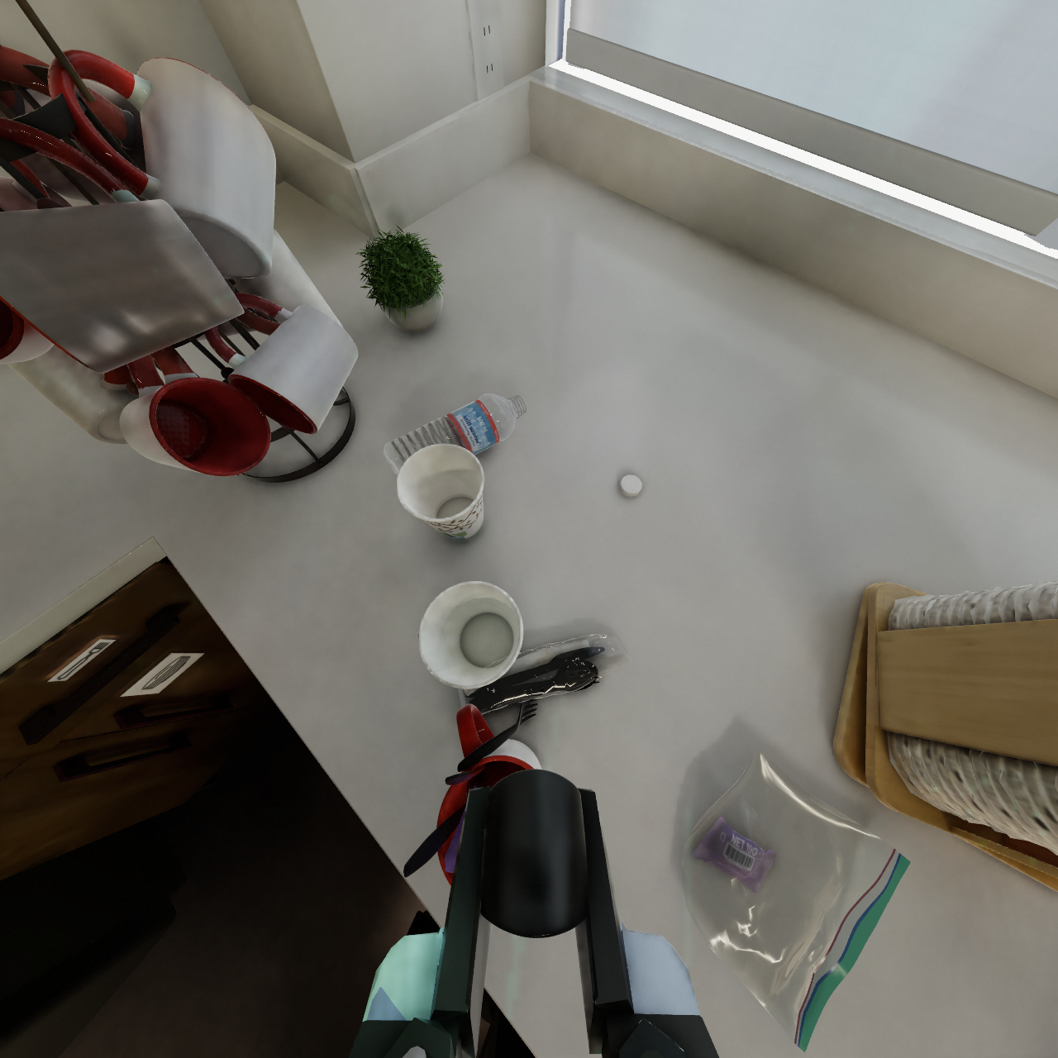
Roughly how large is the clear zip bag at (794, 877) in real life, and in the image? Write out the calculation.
Physical size ≈ 16.7 cm
Opposite edges: (728, 967), (843, 813)
Size in the image = √((843 − 728)² + (967 − 813)²) = 192 px
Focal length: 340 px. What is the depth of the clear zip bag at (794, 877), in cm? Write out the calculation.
Depth = focal length × physical size ÷ size in the image = 340 × 16.7 ÷ 192 = 29.6 cm
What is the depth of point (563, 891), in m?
0.07
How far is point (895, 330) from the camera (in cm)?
55.6
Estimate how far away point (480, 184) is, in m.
0.72
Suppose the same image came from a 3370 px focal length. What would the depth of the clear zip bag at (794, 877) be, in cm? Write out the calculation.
Depth = focal length × physical size ÷ size in the image = 3370 × 16.7 ÷ 192 = 293.1 cm
